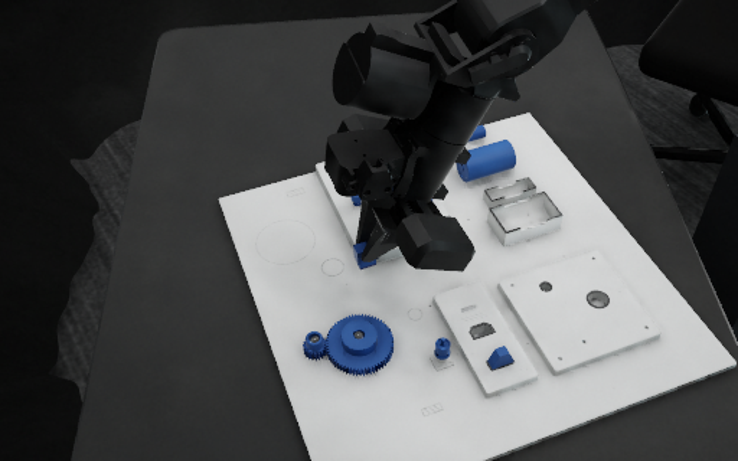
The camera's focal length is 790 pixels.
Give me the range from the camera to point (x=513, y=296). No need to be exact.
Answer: That's 75 cm.
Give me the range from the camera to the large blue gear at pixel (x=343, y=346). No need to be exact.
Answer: That's 71 cm.
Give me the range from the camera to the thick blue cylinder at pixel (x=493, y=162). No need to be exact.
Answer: That's 86 cm.
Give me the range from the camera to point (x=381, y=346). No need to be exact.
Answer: That's 72 cm.
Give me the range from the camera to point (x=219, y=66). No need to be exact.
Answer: That's 104 cm.
